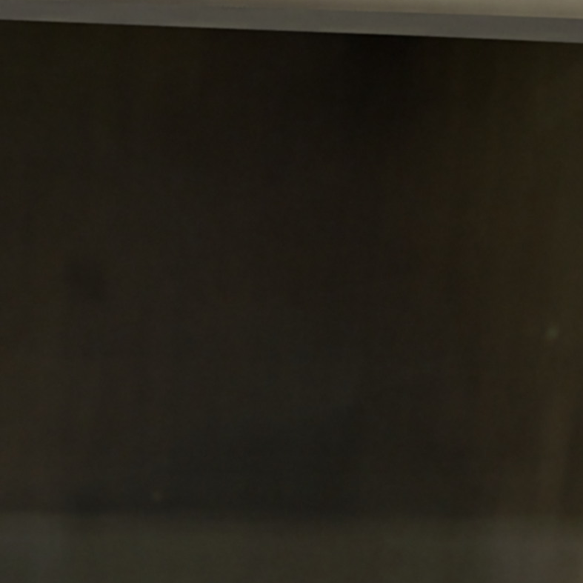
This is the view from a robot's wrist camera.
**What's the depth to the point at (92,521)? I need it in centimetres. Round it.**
approx. 27 centimetres

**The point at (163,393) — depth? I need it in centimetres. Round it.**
approx. 26 centimetres

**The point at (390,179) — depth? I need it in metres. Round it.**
approx. 0.25 metres

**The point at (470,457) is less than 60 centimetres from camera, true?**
yes

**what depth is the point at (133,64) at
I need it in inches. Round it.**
approx. 9 inches

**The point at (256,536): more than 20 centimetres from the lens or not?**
yes

